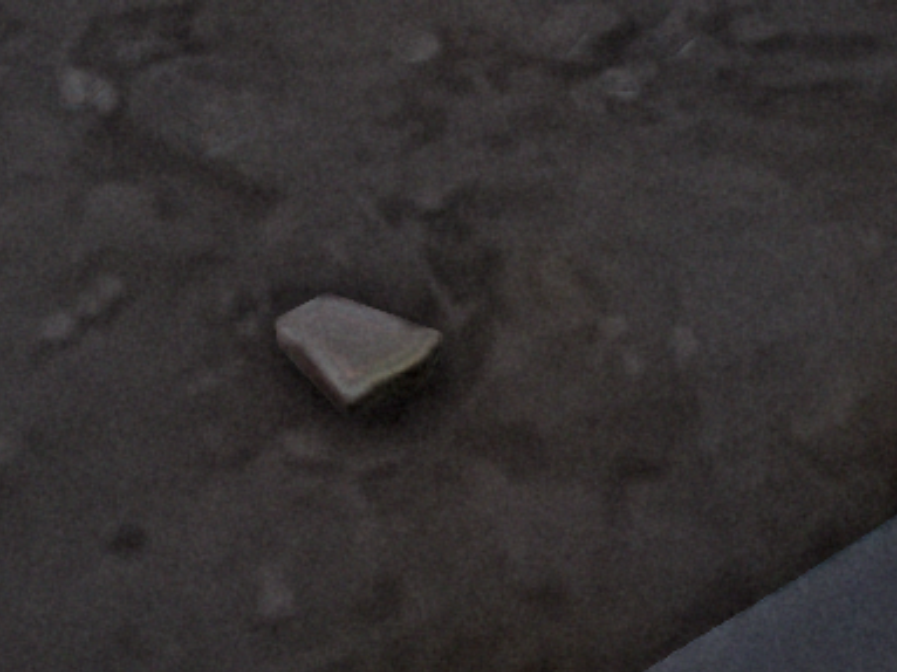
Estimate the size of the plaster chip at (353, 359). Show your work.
Physical span ≈ 3.1 cm
Endpoints: (276, 333), (428, 385)
Span in the image = √((428 - 276)² + (385 - 333)²) = 161 px
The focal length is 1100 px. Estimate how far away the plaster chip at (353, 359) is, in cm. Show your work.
Distance from the camera = focal length × physical span / span in the image = 1100 × 3.1 / 161 = 21.2 cm
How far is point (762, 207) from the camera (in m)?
0.240
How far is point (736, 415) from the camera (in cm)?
21.1
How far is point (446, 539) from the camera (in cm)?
19.6
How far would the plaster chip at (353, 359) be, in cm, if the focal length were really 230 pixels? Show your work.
Distance from the camera = focal length × physical span / span in the image = 230 × 3.1 / 161 = 4.4 cm
